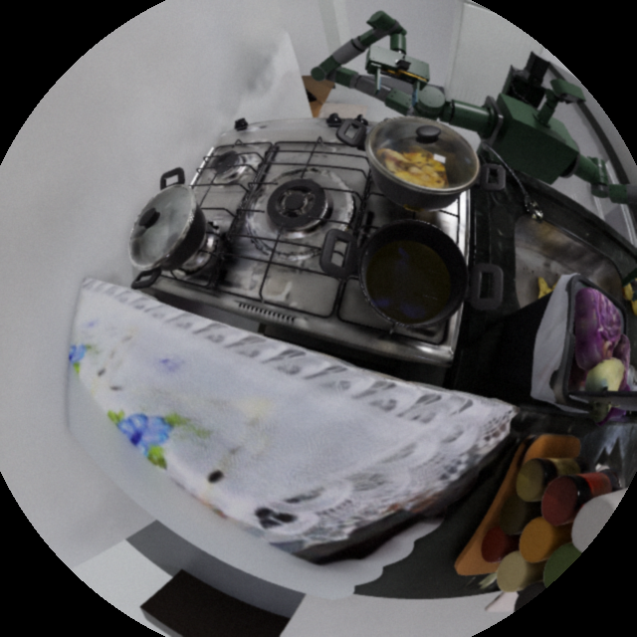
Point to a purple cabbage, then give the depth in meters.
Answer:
(592, 315), 0.171 meters

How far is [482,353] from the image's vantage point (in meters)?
0.395

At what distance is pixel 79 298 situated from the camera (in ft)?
1.138

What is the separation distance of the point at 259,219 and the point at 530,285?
0.790 meters

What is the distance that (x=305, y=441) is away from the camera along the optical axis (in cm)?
22.9

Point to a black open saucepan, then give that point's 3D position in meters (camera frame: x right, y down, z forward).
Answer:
(387,265), at (0.114, -0.087, 0.382)

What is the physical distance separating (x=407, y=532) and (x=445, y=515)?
0.157ft

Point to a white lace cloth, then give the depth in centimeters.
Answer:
[185, 412], 25.8 centimeters

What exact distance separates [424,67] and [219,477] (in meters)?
0.902

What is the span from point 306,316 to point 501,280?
1.094 ft

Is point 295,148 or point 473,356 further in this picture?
point 295,148

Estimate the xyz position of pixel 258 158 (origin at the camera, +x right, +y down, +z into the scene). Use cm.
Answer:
(-16.0, -42.4, 53.7)

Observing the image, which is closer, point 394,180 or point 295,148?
point 394,180

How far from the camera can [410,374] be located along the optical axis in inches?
31.42

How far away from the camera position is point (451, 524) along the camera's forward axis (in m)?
0.185

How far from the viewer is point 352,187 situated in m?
0.474

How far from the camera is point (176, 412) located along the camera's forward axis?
0.854 feet

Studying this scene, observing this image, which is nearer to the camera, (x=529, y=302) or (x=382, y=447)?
(x=382, y=447)

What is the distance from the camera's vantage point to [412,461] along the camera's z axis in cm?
20.6

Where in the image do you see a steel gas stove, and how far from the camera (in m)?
(349, 331), 0.423 m

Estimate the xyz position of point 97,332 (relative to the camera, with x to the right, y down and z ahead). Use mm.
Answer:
(-405, 26, 315)
